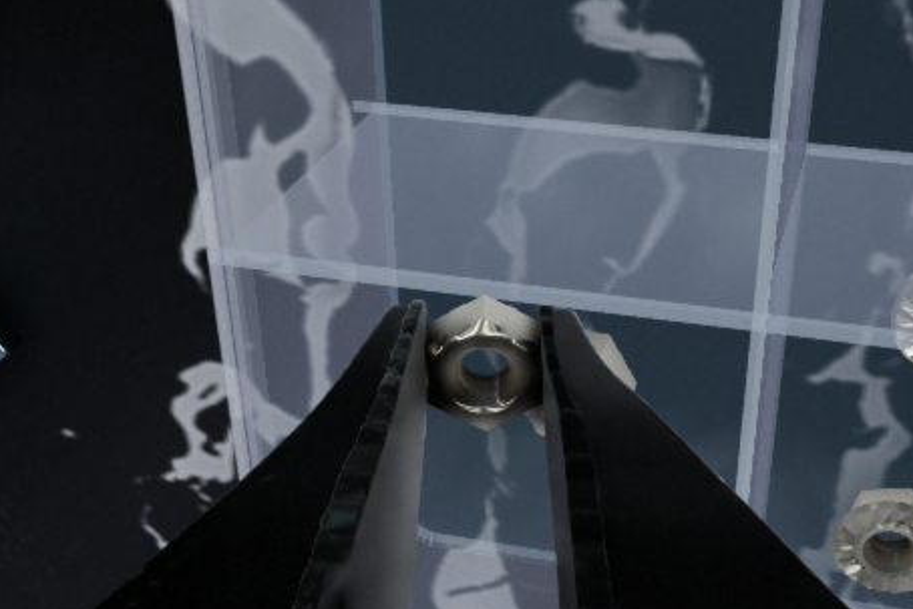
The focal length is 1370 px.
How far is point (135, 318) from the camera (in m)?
0.18
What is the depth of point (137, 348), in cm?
18.3
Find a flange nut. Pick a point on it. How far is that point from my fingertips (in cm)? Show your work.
Where the fingertips would meet: at (486, 427), depth ≈ 15.3 cm
Flange nut: at (859, 547), depth ≈ 16.1 cm
Forward = object depth - fingertip depth = 16.1 - 15.3 = 0.8 cm
Right of the fingertips ≈ 4.3 cm
Down from the fingertips ≈ 1.5 cm
Distance = √(forward² + right² + down²) = √(0.8² + 4.3² + 1.5²) = 4.6 cm
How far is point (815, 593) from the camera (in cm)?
9.6
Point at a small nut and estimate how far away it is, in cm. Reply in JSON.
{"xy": [443, 336], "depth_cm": 14.3}
